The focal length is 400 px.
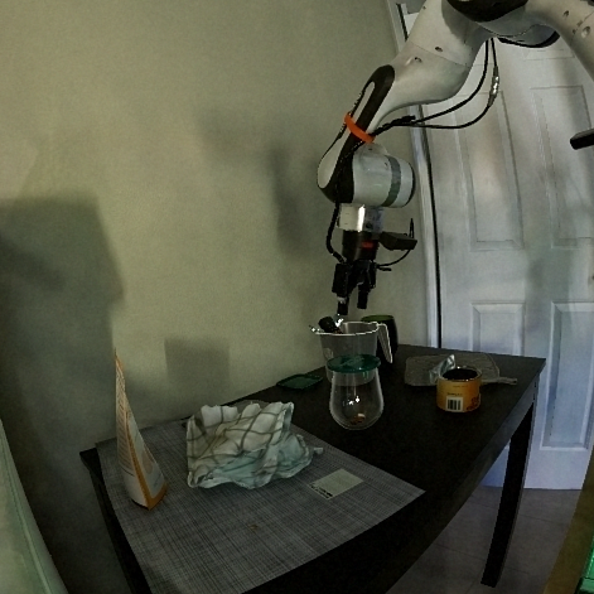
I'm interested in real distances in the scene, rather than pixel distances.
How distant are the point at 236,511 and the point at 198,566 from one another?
10.4 cm

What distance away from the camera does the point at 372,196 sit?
0.68 m

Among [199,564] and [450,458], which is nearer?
[199,564]

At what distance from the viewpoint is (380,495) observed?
0.45 meters

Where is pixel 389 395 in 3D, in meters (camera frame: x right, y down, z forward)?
(0.186, 0.195, 0.778)

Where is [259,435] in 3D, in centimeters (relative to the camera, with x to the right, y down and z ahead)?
(-4.8, 18.2, 50.6)

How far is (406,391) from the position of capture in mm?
787

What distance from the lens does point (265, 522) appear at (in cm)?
41.0

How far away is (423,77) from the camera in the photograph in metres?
0.52

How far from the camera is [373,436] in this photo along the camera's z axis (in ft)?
1.99

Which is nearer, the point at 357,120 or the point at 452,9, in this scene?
the point at 452,9

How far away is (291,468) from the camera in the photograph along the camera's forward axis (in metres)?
0.50

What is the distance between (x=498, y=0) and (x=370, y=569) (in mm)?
625

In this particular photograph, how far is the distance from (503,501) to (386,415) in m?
0.58

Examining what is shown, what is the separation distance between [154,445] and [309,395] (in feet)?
1.11

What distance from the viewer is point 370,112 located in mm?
571

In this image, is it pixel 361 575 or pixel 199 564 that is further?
pixel 199 564
